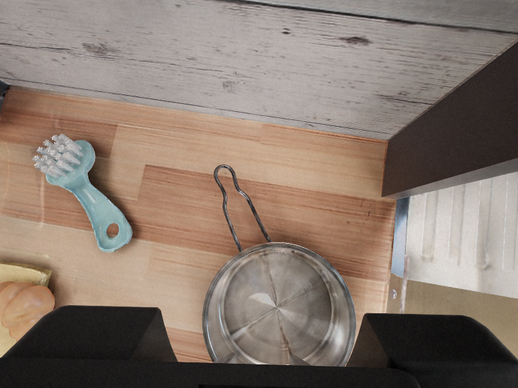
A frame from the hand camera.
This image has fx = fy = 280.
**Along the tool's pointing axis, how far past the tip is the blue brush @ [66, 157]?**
0.083 m

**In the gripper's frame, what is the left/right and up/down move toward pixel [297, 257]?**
right by 0.024 m / up by 0.015 m

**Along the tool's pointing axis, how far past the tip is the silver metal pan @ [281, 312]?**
0.057 m

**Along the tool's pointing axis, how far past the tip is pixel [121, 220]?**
0.087 m

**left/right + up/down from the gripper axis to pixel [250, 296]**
left by 0.010 m / down by 0.011 m

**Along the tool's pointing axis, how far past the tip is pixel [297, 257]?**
0.074 m

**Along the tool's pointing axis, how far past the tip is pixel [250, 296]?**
0.063 m

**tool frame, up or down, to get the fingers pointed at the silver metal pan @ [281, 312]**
down

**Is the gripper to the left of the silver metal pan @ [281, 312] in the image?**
yes

